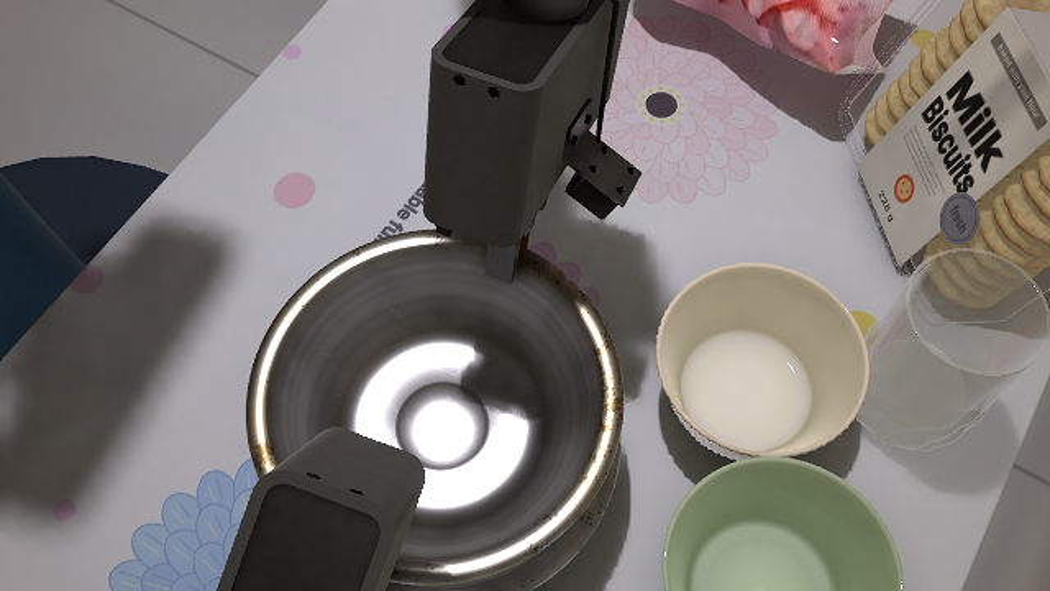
Input: distance camera the clear cup
[centimeters]
Output: 56.1 cm
Input: How much is the width of the cream white bowl at pixel <781, 365>? [centimeters]
Output: 11.2 cm
Input: What's the spatial distance between the clear cup at pixel <988, 330> and the cream white bowl at pixel <781, 365>? [centimeters]
Output: 11.4 cm
